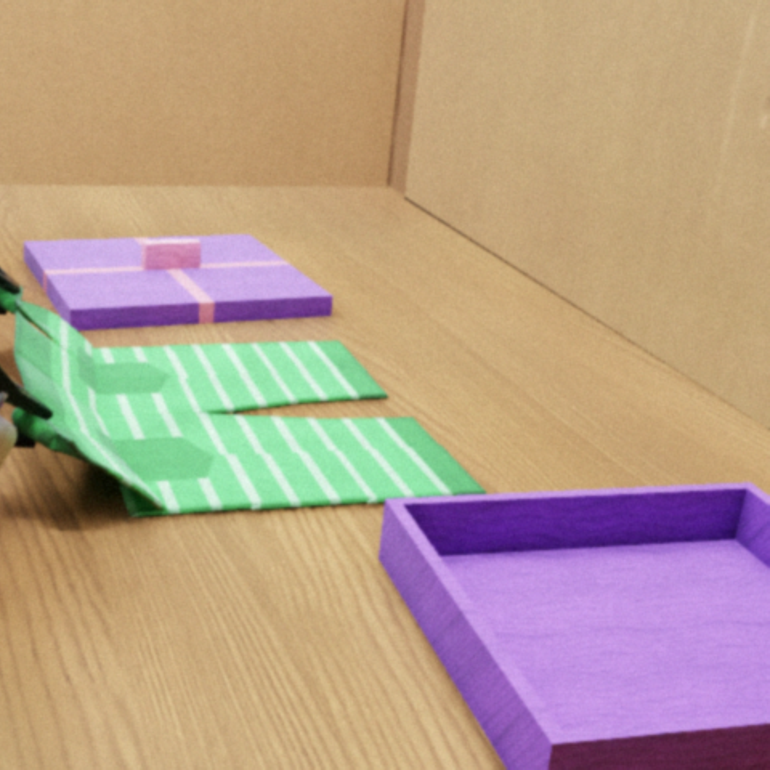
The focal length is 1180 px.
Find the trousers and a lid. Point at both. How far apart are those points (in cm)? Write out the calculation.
Trousers: pixel (159, 409), depth ≈ 86.1 cm
Lid: pixel (169, 278), depth ≈ 112.2 cm
Difference across the image ≈ 12.0 cm
Depth difference = 112.2 - 86.1 = 26.1 cm
Straight-line distance = sqrt(difference across the image^2 + depth difference^2) = sqrt(12.0^2 + 26.1^2) = 28.7 cm
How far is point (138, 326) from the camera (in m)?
1.04
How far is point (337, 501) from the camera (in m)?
0.74
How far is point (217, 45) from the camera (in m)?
1.55
